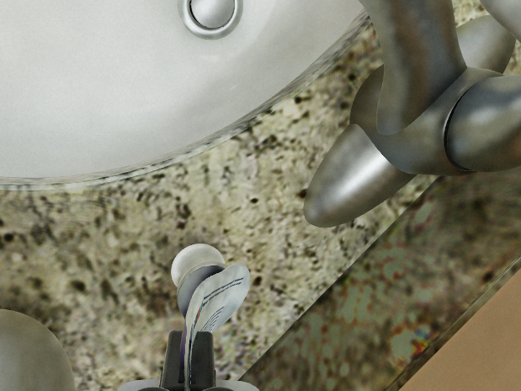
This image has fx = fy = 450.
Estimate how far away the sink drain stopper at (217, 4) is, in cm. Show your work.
True span ≈ 3.6 cm
Edges: (191, 4), (233, 4)
Apparent span = 233 − 191 = 42 px
Depth = focal length × true span / apparent span = 450 × 3.6 / 42 = 38.6 cm
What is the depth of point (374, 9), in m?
0.17
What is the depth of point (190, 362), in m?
0.12
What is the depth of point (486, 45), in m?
0.24
